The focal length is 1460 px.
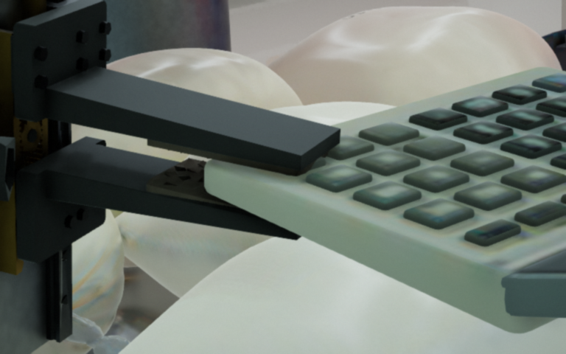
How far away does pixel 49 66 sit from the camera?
0.399m

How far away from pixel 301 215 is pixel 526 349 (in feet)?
0.629

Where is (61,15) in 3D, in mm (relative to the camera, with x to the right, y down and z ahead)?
(-61, -44, 400)

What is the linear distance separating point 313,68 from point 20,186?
71.9 cm

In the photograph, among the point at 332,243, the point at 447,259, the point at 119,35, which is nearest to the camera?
the point at 447,259

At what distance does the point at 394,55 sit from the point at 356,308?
552 millimetres

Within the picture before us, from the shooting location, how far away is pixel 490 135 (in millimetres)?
404

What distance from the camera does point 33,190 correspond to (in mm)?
404

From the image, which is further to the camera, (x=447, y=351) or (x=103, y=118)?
(x=447, y=351)

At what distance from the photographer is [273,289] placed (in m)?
0.584

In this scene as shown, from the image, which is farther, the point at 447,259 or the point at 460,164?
the point at 460,164

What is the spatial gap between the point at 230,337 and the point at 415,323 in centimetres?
8.3

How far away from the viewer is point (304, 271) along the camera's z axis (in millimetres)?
585

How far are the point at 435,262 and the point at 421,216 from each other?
18 mm

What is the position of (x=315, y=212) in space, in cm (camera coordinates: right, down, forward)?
(0.8, 0.9, 35.5)

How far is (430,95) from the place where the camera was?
41.27 inches

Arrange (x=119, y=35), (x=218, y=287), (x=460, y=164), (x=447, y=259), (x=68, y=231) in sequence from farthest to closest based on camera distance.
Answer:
(x=119, y=35), (x=218, y=287), (x=68, y=231), (x=460, y=164), (x=447, y=259)

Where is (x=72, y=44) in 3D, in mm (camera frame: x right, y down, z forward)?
(-59, -37, 408)

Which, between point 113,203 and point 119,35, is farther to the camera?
point 119,35

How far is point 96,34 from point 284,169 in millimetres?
80

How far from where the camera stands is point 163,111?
391mm

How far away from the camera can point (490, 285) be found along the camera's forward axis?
318mm

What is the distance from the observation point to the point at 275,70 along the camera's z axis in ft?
3.765
